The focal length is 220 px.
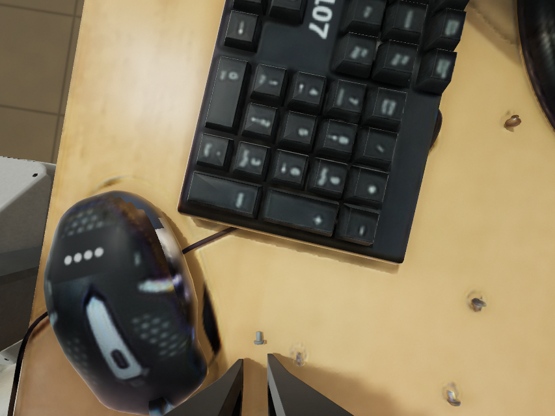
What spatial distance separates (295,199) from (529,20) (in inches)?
6.66

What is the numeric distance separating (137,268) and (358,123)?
12.4 centimetres

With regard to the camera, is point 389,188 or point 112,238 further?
point 389,188

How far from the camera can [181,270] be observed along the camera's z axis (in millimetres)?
107

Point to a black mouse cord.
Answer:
(18, 368)

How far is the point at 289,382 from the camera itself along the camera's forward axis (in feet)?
0.27

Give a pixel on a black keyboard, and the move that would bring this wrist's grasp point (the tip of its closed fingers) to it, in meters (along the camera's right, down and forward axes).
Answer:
(294, 168), offset (0.020, -0.108, -0.017)

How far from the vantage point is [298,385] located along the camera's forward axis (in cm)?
7.9

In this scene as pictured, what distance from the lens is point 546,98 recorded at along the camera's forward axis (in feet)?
0.45

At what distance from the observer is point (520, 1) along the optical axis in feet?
0.46

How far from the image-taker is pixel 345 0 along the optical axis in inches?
4.49

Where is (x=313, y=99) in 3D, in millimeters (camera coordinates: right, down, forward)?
(17, -52, 107)

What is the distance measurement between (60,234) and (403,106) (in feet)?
0.55

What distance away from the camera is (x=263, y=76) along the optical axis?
0.11m

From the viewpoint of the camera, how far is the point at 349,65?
0.360 ft

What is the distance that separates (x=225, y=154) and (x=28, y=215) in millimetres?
633

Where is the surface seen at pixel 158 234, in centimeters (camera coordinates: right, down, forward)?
(-5.7, 1.3, 10.2)
